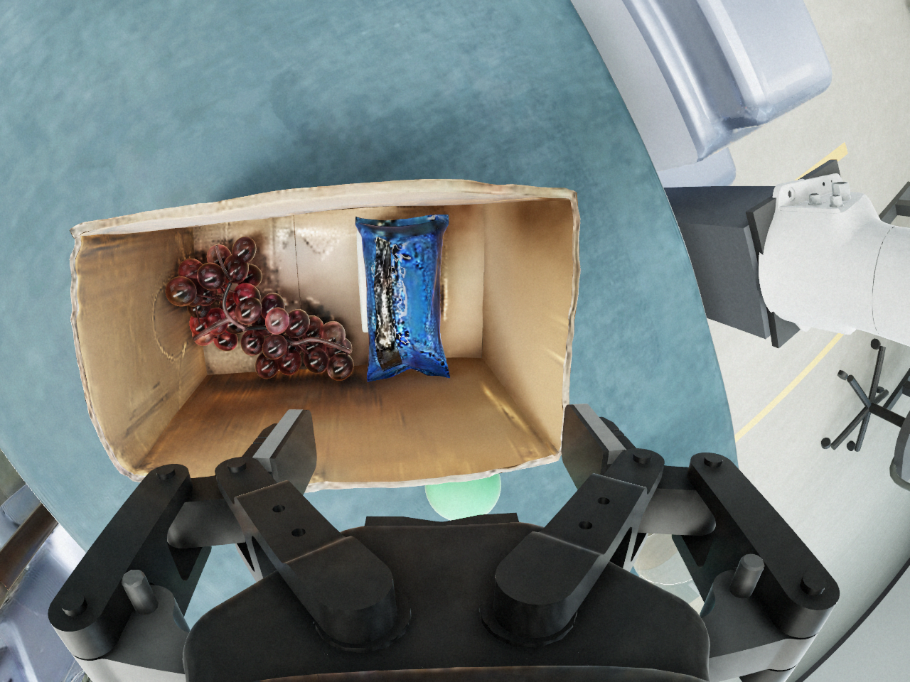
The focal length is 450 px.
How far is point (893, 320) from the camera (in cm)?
25.9
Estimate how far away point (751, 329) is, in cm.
46.0
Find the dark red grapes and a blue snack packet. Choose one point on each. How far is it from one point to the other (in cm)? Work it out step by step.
Dark red grapes: pixel (270, 317), depth ≈ 27.4 cm
Blue snack packet: pixel (389, 273), depth ≈ 27.2 cm
Offset across the image ≈ 8.4 cm
Depth offset = 27.4 - 27.2 = 0.2 cm
Straight-line distance = sqrt(offset across the image^2 + depth offset^2) = sqrt(8.4^2 + 0.2^2) = 8.4 cm
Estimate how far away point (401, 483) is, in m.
0.206
